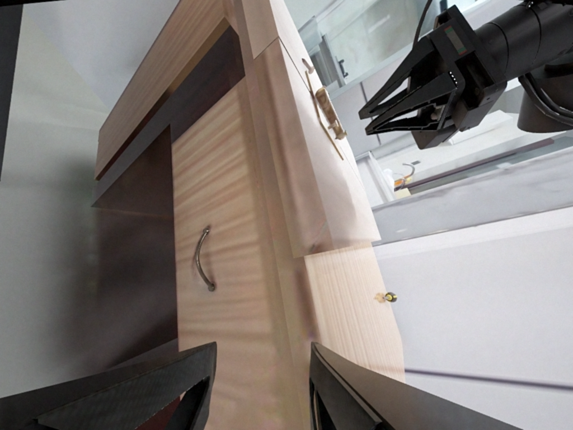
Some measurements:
What's farther from the viewpoint: the brass hinge at (x=327, y=111) or the wooden board at (x=317, y=188)? Answer in a sentence.
The brass hinge lies farther out.
What's the as-the-crow-flies distance from the point at (x=386, y=113) to the brass hinge at (x=327, y=111)? No need to be exact. Tell me briefly.
7 centimeters or so.
Distance of the point at (x=320, y=119) from the lens? No need to be exact. Answer in a sentence.
It's about 19 centimeters away.
How far is the point at (x=179, y=278) located from the wooden board at (x=317, y=188)? No need to be exact. Tell me briefly.
Approximately 22 centimeters.
I'd like the distance from the camera to the point at (x=515, y=72). No need to be exact. Answer in a sentence.
It's roughly 16 centimeters from the lens.
What's the z-distance of the point at (x=259, y=403) from the camera? No need to be exact. Tell me briefly.
Roughly 14 centimeters from the viewpoint.
Which is at less depth: the point at (x=316, y=111) or the point at (x=179, y=278)? Answer in a sentence.
I'd say the point at (x=316, y=111).
